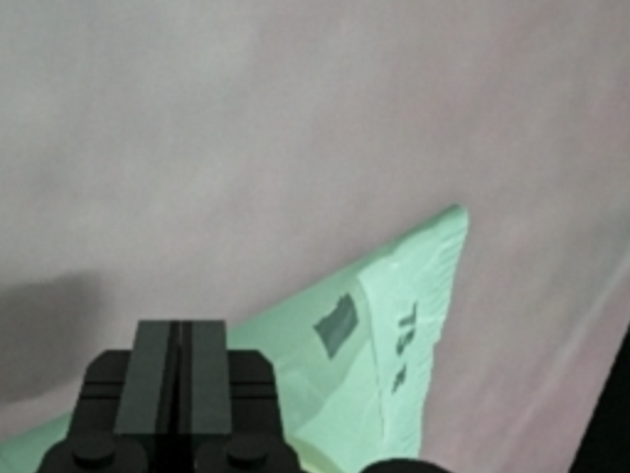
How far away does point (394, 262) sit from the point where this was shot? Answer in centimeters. 22.3
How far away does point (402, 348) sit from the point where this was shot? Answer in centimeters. 23.7
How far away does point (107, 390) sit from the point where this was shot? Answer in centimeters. 13.6
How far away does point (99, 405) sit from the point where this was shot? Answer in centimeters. 13.2
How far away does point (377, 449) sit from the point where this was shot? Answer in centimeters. 22.2
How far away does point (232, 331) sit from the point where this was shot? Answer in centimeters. 19.8
